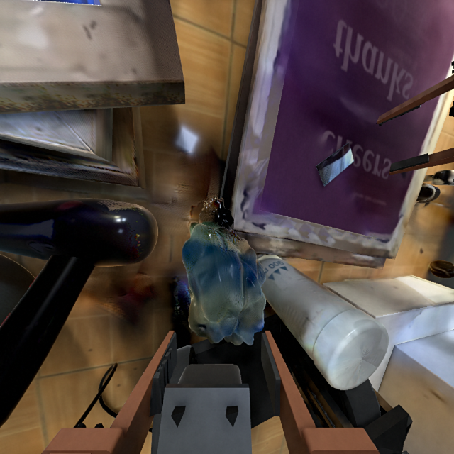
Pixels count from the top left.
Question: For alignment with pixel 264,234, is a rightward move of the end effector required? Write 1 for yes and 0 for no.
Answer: 1

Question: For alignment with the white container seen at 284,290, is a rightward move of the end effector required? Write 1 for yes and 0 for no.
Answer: 1

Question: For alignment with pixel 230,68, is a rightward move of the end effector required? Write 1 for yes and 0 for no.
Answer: 1

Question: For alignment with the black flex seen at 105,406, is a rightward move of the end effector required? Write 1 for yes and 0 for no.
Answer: 0

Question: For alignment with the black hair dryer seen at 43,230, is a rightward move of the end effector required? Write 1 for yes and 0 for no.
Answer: 0

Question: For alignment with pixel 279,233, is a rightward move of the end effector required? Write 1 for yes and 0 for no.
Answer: 1

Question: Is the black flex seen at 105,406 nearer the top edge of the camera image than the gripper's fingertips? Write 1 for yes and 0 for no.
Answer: 0

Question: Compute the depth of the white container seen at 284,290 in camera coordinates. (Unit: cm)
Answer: about 22.6 cm

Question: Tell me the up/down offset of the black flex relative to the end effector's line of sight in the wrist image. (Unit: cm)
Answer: down by 28.6 cm

